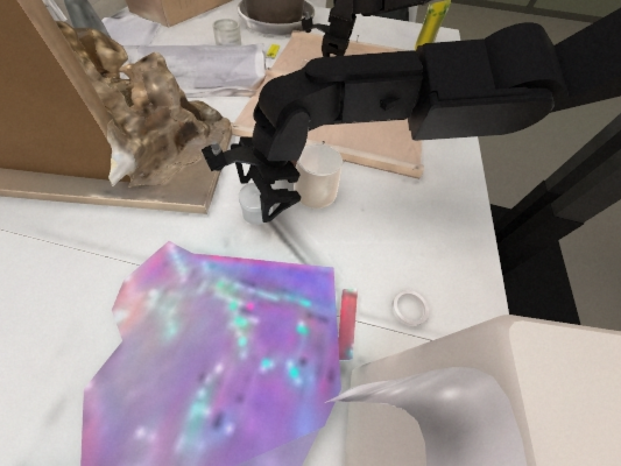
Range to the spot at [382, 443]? I'd estimate 264 millimeters.
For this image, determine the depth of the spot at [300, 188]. About 532 millimeters from the camera.
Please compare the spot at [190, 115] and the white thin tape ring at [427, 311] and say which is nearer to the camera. It's the white thin tape ring at [427, 311].
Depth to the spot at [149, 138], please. Roughly 518 millimeters.
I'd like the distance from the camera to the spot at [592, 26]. Depth: 372 millimeters.
